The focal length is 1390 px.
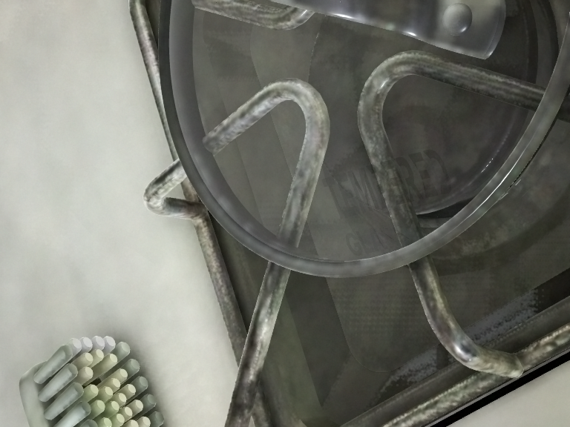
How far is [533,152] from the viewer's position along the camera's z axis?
0.358 metres

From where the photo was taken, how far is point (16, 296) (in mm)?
586

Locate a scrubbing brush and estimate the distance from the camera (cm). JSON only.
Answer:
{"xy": [41, 390], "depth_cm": 50.1}

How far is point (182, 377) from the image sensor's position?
509 mm

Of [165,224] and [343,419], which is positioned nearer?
[343,419]

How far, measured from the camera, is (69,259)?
1.845 feet

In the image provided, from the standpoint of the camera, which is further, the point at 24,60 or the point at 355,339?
the point at 24,60

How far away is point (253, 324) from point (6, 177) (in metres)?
0.204

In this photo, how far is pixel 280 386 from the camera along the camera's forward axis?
1.559ft

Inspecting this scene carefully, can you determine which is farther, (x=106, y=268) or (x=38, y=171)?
(x=38, y=171)

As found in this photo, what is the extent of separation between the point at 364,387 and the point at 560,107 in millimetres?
149

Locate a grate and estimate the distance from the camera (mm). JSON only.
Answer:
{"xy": [261, 334], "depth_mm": 433}

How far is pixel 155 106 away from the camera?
53.4cm

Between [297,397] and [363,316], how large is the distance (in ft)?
0.118

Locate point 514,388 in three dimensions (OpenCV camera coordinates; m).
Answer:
(0.073, 0.055, 0.439)

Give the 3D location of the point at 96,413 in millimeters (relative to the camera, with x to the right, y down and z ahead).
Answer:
(-67, 71, 493)

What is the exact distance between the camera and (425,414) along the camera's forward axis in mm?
425

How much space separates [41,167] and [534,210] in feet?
0.767

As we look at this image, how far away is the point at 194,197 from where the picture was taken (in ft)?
1.661
